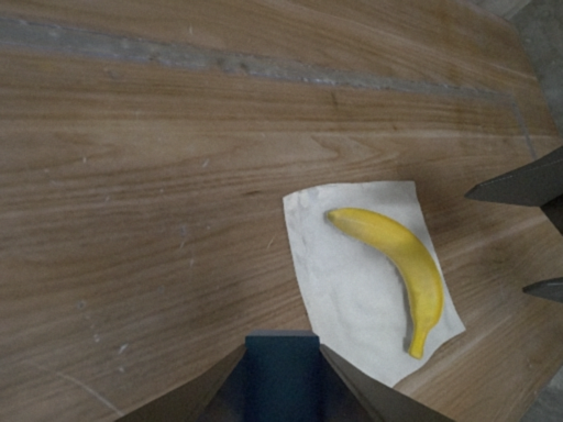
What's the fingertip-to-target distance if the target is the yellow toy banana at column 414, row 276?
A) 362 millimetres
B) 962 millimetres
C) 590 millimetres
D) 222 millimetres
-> D)
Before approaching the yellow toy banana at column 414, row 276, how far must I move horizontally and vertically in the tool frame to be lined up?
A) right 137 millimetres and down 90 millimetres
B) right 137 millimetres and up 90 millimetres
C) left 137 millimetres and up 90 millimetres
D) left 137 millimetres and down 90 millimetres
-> A)
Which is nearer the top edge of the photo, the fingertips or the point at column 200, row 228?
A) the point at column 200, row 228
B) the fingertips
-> A)
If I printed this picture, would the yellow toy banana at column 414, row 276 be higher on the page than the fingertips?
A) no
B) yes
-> B)
